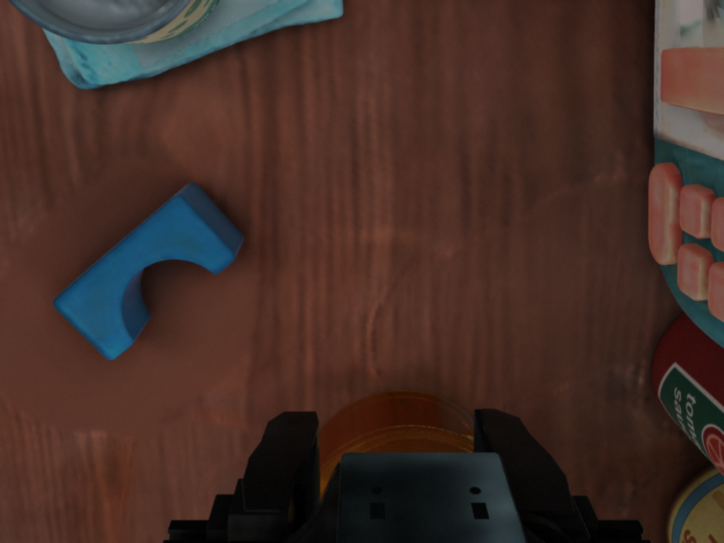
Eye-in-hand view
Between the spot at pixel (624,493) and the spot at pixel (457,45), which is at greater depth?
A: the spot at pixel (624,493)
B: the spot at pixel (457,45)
A
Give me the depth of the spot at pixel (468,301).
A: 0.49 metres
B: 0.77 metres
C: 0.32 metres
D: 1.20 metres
C
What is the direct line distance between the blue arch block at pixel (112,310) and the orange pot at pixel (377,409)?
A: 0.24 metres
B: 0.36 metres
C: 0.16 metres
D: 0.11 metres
D
